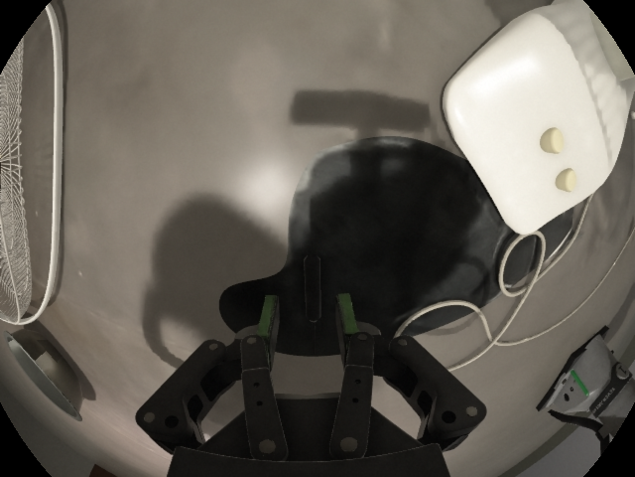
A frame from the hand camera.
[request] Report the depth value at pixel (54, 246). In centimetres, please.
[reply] 14 cm
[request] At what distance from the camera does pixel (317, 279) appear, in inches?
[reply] 6 in
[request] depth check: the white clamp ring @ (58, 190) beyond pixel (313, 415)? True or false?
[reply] true
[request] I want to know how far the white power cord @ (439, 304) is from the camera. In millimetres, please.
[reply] 182 mm
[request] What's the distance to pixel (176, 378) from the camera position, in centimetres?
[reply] 8 cm
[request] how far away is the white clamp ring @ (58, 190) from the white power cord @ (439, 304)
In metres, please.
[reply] 0.36 m
